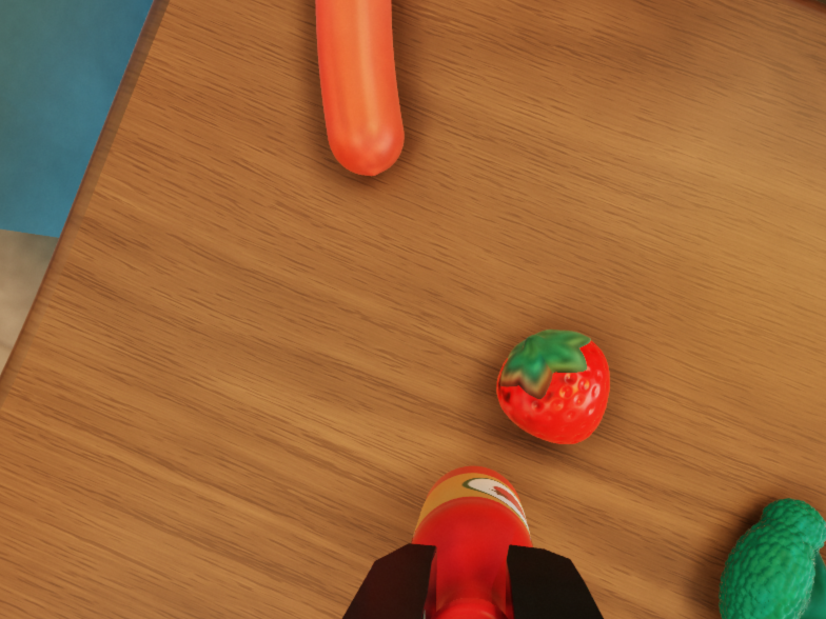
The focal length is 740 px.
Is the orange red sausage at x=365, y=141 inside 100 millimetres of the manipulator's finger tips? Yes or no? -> no
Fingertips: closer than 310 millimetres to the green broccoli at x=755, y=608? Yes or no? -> yes
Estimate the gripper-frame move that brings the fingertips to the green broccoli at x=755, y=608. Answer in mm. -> right by 93 millimetres, down by 65 millimetres, forward by 70 millimetres
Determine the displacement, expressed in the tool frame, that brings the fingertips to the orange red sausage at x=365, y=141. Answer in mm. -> left by 36 millimetres, up by 77 millimetres, forward by 131 millimetres
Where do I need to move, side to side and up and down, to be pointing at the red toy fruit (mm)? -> right by 19 millimetres, up by 8 millimetres
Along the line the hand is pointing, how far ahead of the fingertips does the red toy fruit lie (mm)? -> roughly 90 millimetres
